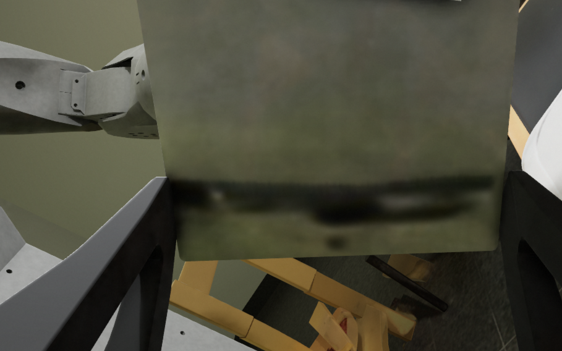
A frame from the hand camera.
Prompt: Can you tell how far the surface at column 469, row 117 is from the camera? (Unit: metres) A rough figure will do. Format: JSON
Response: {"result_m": 0.12}

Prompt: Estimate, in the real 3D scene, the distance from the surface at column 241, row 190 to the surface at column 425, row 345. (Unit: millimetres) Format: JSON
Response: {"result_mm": 1856}

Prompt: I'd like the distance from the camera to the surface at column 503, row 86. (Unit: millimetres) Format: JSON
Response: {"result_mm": 117}

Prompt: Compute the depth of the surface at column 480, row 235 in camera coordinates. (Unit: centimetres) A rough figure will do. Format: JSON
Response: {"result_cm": 13}

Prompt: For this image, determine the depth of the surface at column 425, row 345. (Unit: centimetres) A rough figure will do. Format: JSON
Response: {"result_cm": 185}

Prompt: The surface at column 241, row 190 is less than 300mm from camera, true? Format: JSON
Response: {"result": true}

